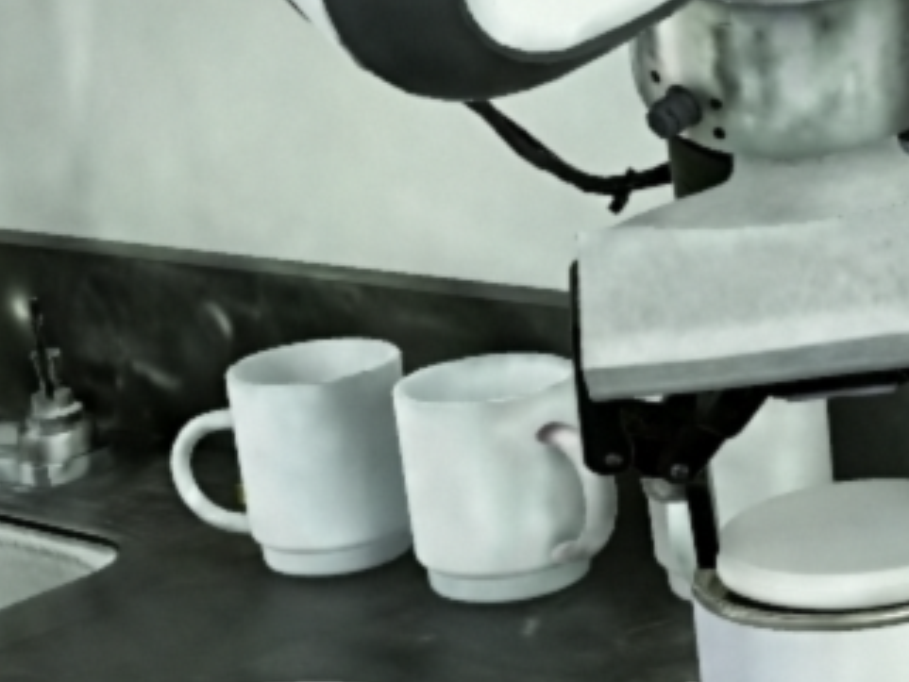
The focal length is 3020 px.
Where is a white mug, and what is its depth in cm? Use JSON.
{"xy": [346, 462], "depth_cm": 132.2}
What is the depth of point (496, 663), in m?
1.21
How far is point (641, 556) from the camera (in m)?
1.31
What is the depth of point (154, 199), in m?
1.60
